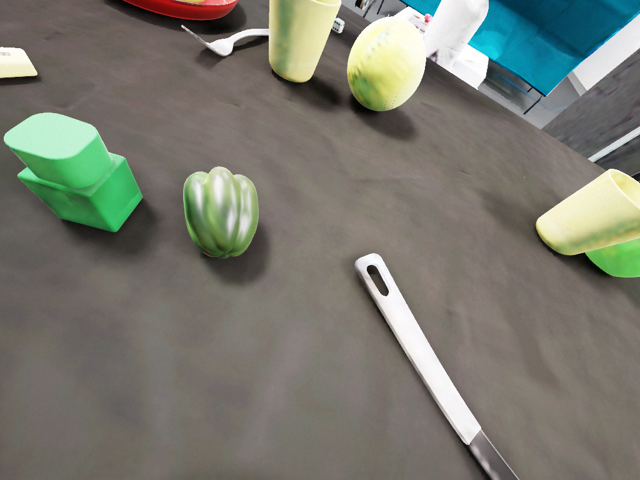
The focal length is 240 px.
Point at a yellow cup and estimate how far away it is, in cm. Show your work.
Position in the image: (599, 205)
Edges: (583, 187), (599, 248)
Span in the image = √((599 − 583)² + (248 − 187)²) = 63 px
True span ≈ 6.9 cm
Depth = focal length × true span / span in the image = 240 × 6.9 / 63 = 26.3 cm
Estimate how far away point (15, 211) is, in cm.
13.7
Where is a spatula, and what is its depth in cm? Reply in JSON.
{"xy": [392, 309], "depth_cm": 17.4}
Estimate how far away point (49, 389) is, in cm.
10.7
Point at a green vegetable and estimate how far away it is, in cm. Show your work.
Position in the image: (231, 207)
Edges: (217, 166), (226, 258)
Span in the image = √((226 − 217)² + (258 − 166)²) = 92 px
True span ≈ 5.4 cm
Depth = focal length × true span / span in the image = 240 × 5.4 / 92 = 14.1 cm
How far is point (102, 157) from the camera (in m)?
0.12
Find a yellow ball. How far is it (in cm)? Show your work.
Position in the image: (378, 87)
Edges: (347, 64), (425, 64)
Span in the image = 425 − 347 = 78 px
True span ≈ 8.9 cm
Depth = focal length × true span / span in the image = 240 × 8.9 / 78 = 27.4 cm
